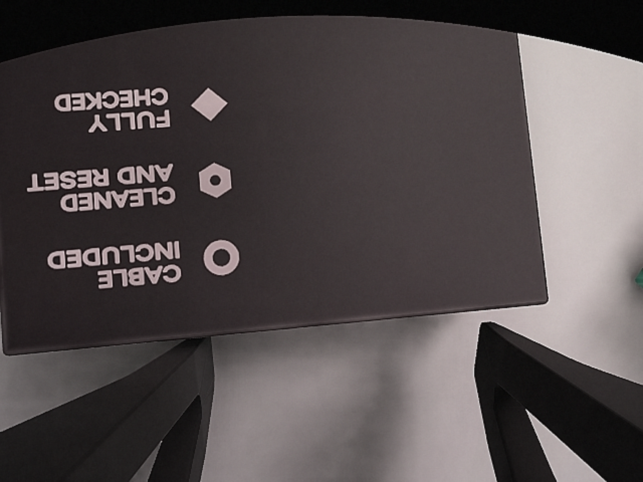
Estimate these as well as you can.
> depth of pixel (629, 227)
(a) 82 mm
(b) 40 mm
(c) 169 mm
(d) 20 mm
(c)
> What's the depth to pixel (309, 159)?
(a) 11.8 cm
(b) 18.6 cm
(a)
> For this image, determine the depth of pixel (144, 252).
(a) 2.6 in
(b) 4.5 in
(b)
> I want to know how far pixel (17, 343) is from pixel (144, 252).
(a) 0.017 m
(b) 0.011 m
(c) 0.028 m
(c)
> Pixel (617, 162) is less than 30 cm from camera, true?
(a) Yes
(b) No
(a)
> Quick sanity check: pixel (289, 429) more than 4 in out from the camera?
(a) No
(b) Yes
(b)
